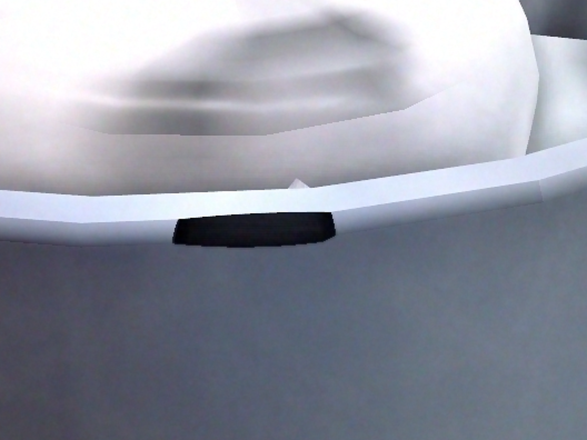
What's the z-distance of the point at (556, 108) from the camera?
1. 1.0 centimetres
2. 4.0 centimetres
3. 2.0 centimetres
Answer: 2
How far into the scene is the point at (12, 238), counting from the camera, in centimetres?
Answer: 1.8 centimetres
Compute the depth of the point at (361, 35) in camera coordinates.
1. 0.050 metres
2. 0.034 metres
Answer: 2
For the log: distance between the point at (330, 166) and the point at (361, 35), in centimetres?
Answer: 0.6 centimetres
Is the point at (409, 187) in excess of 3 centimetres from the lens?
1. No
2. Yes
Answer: 1
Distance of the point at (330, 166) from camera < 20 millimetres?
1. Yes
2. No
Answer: 2
